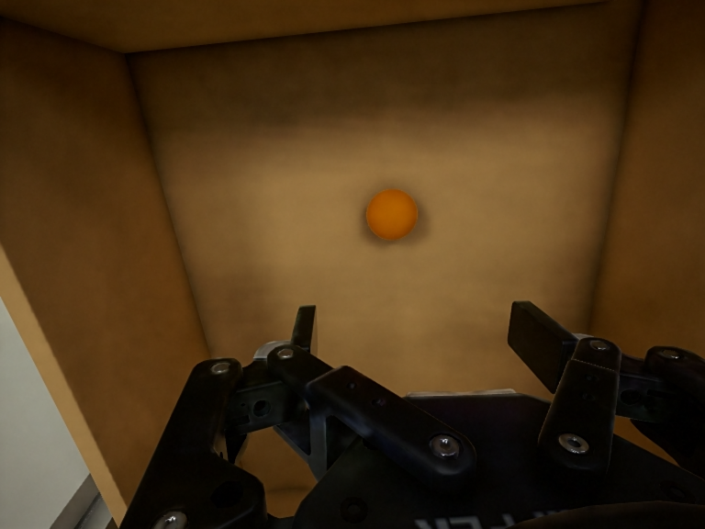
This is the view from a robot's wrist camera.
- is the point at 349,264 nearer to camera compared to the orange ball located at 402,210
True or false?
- False.
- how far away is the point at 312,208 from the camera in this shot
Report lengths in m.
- 0.30m.
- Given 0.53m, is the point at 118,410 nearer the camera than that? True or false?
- True.
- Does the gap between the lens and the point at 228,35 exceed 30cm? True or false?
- False.
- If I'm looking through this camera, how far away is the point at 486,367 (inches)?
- 14in.
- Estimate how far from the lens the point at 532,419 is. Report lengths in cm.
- 9cm.
